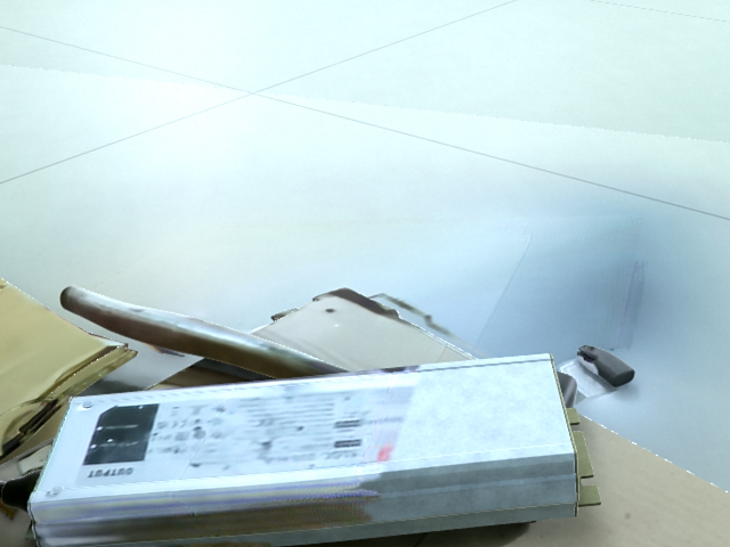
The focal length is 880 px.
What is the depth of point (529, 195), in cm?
69.0
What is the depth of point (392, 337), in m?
0.495
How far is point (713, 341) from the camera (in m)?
0.518
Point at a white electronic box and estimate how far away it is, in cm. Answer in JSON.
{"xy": [127, 496], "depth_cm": 33.4}
